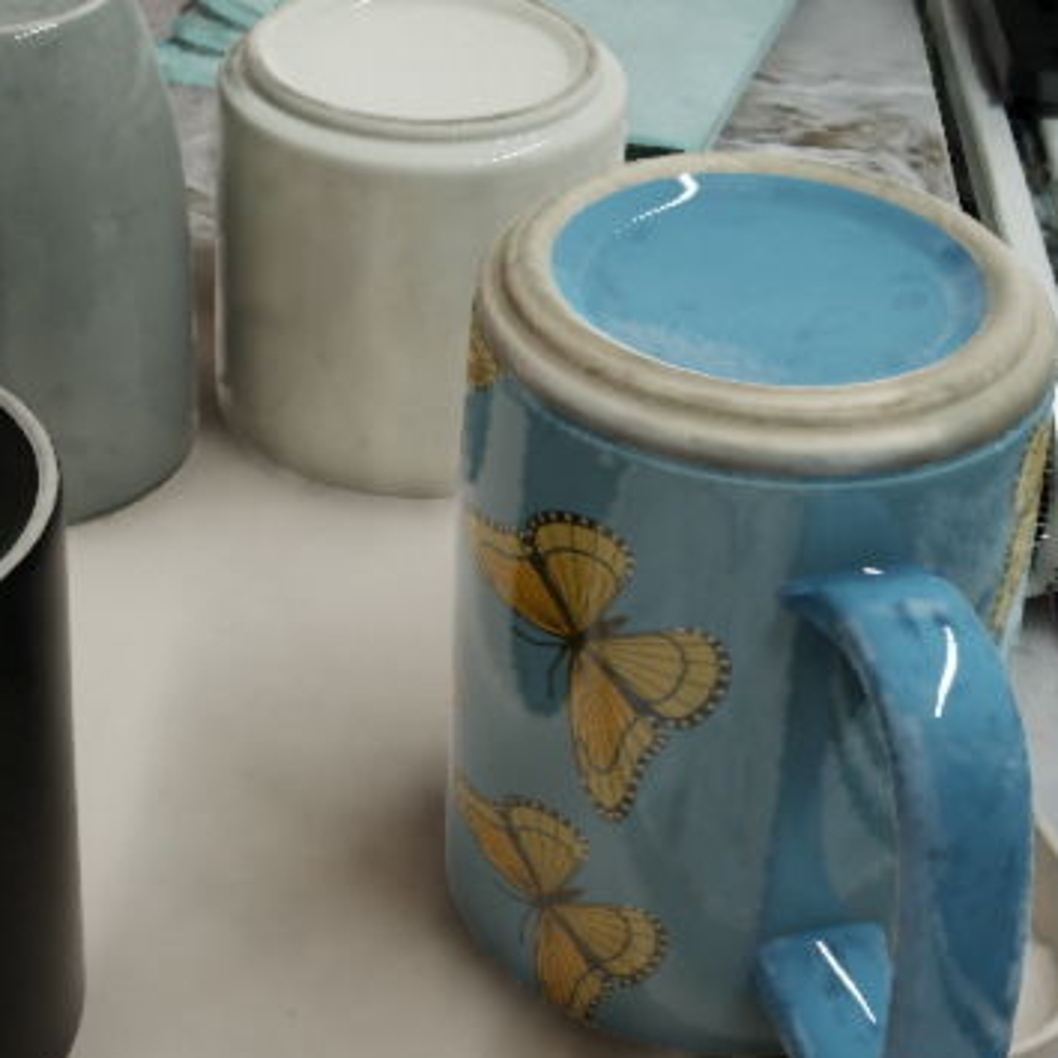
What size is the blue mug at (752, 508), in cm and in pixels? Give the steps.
True size ≈ 13.8 cm
Edge pixels: (726, 1057), (770, 152)
Size in the image = √((770 - 726)² + (1057 - 152)²) = 906 px
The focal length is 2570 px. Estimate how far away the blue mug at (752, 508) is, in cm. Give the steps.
Depth = focal length · true size / size in the image = 2570 · 13.8 / 906 = 39.1 cm
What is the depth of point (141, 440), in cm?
51.0
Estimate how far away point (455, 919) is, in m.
0.417
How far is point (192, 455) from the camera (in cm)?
53.3
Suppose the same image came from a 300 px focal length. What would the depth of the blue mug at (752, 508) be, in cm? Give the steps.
Depth = focal length · true size / size in the image = 300 · 13.8 / 906 = 4.6 cm
